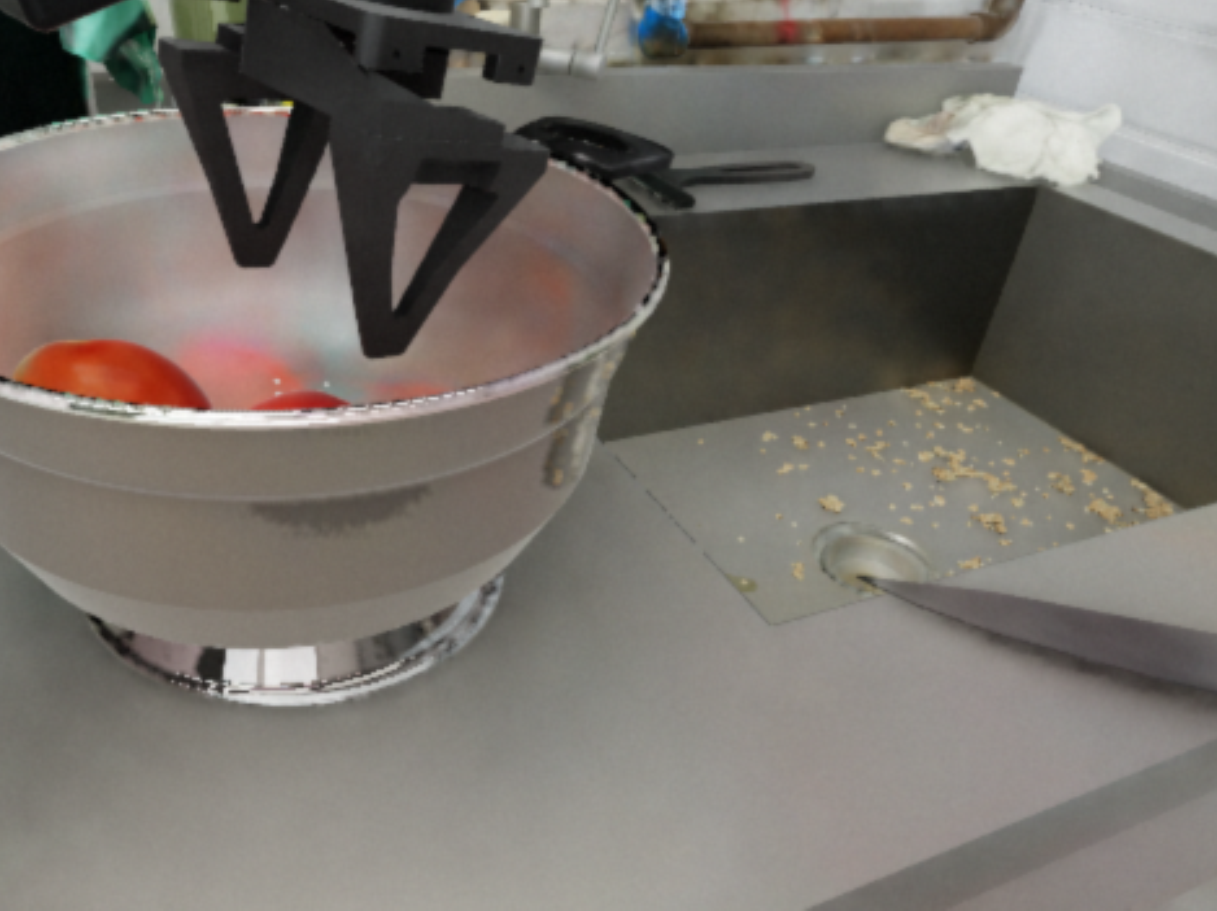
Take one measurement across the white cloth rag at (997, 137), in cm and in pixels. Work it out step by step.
Physical size: about 18.8 cm
Edges: (887, 128), (1099, 146)
Size in the image = sqrt((1099 - 887)^2 + (146 - 128)^2) = 213 px
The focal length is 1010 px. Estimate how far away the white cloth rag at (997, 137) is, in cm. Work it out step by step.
Distance from the camera = focal length * physical size / size in the image = 1010 * 18.8 / 213 = 89.1 cm
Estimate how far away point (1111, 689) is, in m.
0.366
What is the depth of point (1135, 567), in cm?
43.0
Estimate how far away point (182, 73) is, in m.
0.323
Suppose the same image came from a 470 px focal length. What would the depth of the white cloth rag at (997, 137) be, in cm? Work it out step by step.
Distance from the camera = focal length * physical size / size in the image = 470 * 18.8 / 213 = 41.5 cm
